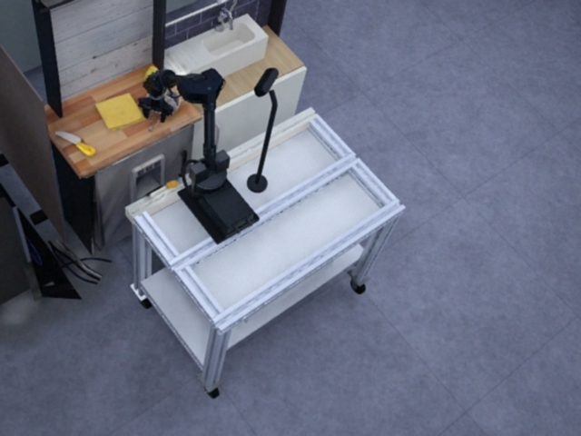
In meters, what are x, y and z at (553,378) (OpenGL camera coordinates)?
(0.894, -0.545, -2.535)

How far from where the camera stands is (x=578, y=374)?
2.559 m

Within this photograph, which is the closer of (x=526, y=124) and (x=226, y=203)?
(x=226, y=203)

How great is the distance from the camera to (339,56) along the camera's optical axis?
3148 millimetres

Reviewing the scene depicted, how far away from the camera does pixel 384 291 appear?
2.602 meters

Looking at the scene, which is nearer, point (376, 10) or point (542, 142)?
point (542, 142)

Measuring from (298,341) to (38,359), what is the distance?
814 mm

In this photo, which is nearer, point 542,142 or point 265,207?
point 265,207

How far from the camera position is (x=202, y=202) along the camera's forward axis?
1989mm

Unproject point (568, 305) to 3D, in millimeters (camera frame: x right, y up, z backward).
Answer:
(1007, -317, -2696)

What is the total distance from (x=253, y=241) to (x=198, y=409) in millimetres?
597

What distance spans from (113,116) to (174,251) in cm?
46.4

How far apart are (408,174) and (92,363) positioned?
1367mm

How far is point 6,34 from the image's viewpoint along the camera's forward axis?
2.584 metres

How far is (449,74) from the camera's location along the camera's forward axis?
3.201m

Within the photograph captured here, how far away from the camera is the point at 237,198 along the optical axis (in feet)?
6.519

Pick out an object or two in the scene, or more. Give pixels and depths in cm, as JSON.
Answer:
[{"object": "yellow square slab", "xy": [110, 109], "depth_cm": 214.5}, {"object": "toy knife", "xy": [72, 137], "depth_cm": 207.5}]

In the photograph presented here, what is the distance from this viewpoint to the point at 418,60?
126.59 inches
